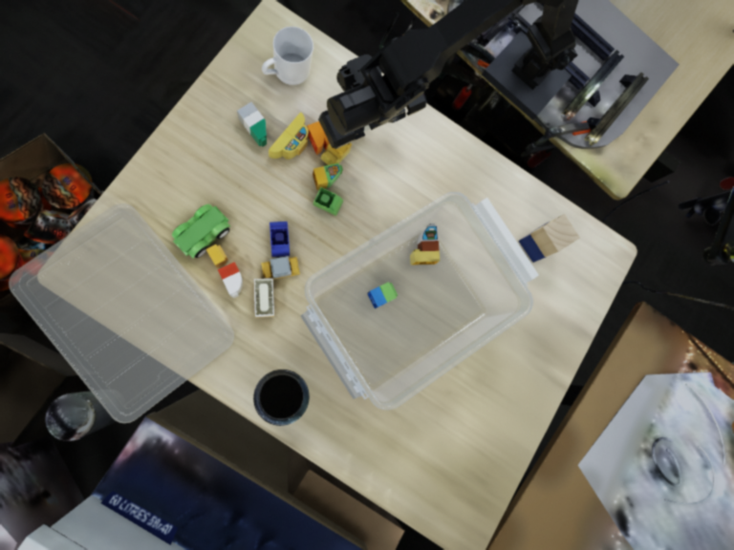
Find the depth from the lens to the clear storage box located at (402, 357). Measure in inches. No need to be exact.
About 39 inches.
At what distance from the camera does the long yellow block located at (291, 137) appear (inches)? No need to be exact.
About 39 inches.
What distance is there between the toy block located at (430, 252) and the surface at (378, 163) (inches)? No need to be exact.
About 8 inches.
